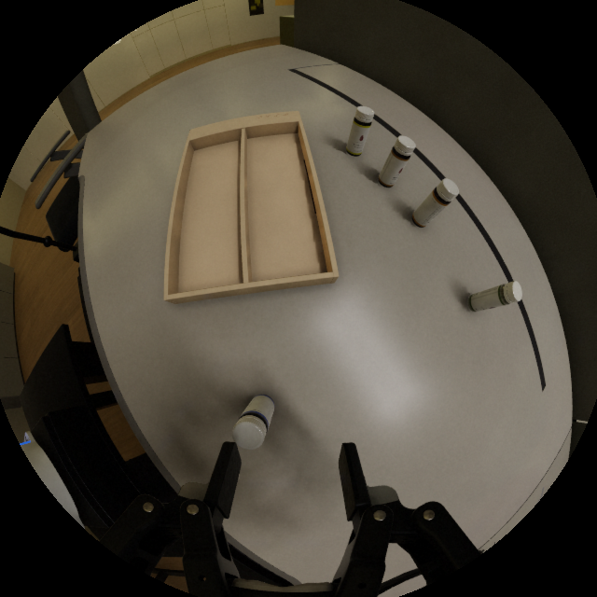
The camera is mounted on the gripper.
Which object lies further away from the lens, the light wooden box @ 232,245 or the chair @ 64,227? -> The chair.
Answer this for the image: the white bottle @ 257,408 closer to the camera than pixel 270,365? -> Yes.
What distance separates pixel 125,200 from the camera in centimetres? No need to be exact. -> ~25 centimetres.
How far is pixel 268,492 to the white bottle @ 257,408 in centimetres? No need to be exact. -> ~14 centimetres.
I'd like to know the distance between the light wooden box @ 232,245 and pixel 270,365. Give it in centimetres. No need to be exact. -> ~13 centimetres.
